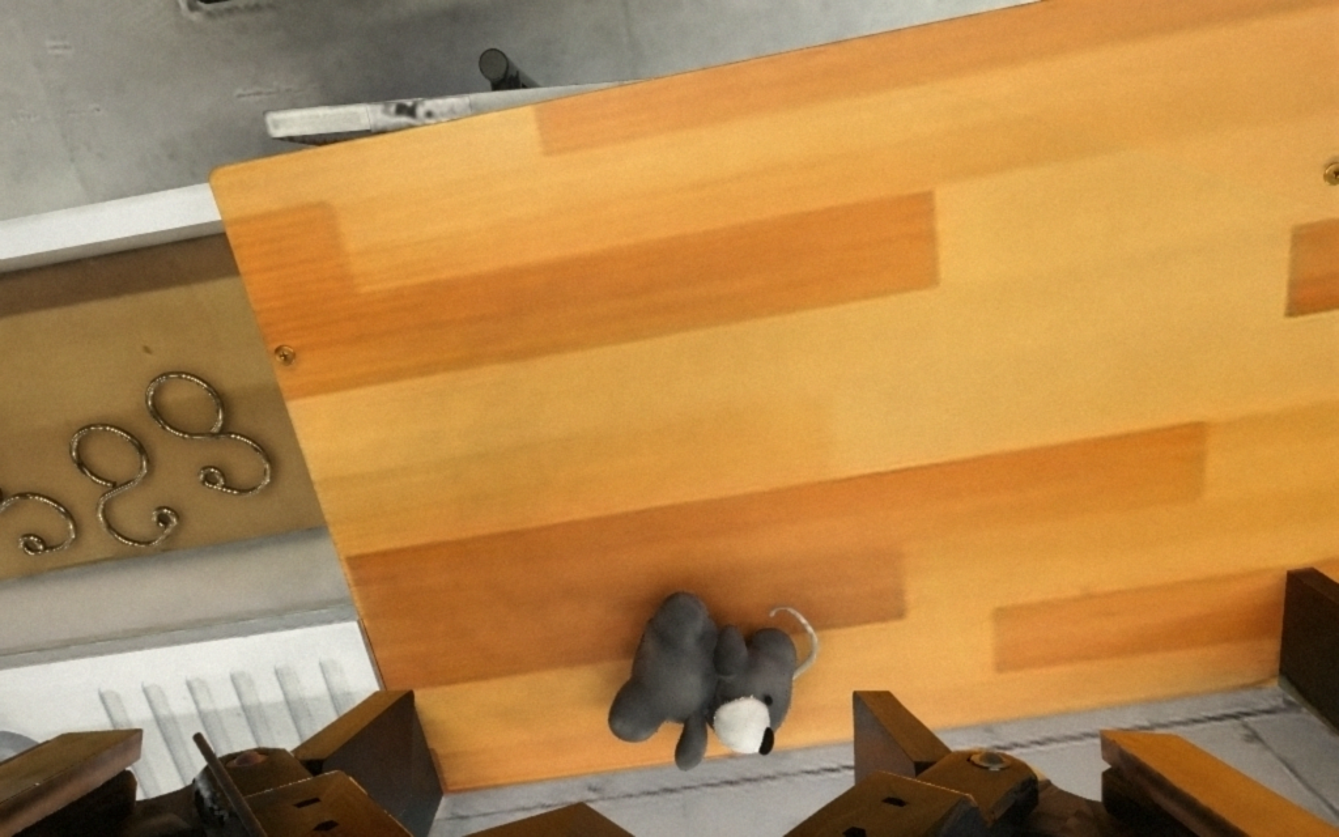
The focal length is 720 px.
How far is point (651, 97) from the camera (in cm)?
21.7
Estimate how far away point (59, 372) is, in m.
0.337
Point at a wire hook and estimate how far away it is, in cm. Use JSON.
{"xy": [22, 542], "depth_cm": 37.0}
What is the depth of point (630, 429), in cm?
24.8
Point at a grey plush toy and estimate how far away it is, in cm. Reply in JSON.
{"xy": [711, 675], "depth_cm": 25.0}
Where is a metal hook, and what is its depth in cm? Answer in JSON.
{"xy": [135, 481], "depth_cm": 35.8}
